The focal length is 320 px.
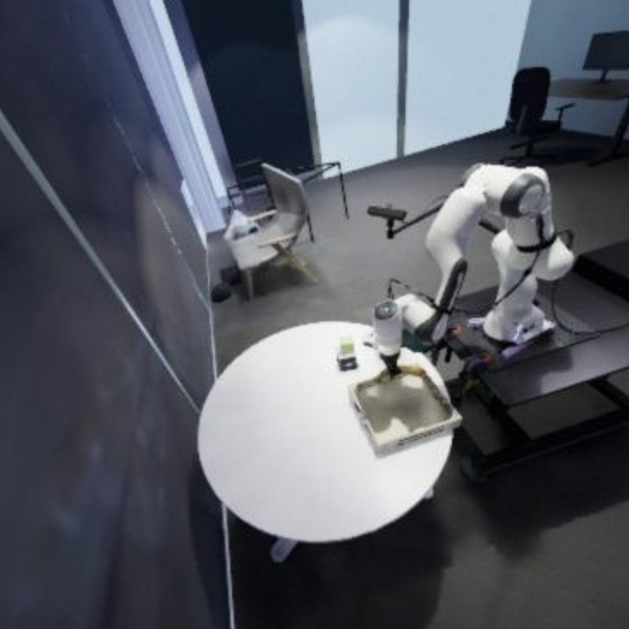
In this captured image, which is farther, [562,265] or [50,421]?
[562,265]

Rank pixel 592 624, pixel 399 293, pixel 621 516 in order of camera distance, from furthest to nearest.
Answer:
1. pixel 399 293
2. pixel 621 516
3. pixel 592 624

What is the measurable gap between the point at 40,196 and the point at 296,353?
1.08m

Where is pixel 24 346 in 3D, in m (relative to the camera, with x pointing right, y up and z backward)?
(-0.689, -0.083, -0.716)

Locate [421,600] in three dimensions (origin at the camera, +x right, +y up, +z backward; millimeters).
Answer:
(453, -1229, -1265)

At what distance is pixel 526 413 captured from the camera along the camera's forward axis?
6.205 ft

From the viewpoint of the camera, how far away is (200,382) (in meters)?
2.04

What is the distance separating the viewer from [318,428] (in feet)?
3.83

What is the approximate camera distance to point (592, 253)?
5.124ft

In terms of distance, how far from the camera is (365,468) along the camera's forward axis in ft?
3.36

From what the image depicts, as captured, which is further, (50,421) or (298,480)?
(298,480)

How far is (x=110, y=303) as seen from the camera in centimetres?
121.8

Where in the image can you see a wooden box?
[418,409]

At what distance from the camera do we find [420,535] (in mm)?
1458

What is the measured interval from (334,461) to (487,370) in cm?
67.6

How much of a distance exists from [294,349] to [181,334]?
34.67 inches

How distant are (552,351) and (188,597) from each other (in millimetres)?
1612

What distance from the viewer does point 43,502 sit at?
23.84 inches
